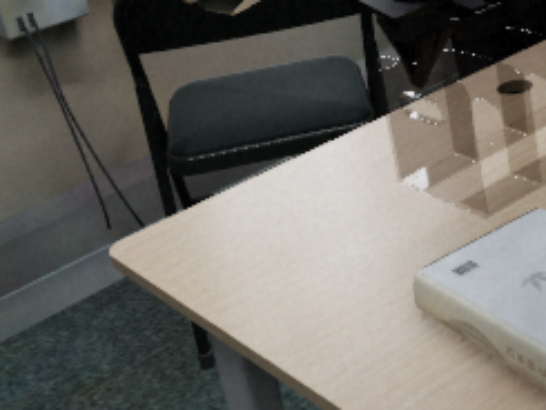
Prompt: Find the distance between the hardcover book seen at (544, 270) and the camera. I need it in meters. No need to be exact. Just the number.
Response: 0.9

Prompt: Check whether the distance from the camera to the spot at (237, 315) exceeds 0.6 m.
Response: Yes.

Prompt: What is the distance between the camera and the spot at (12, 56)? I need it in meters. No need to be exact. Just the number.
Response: 2.3

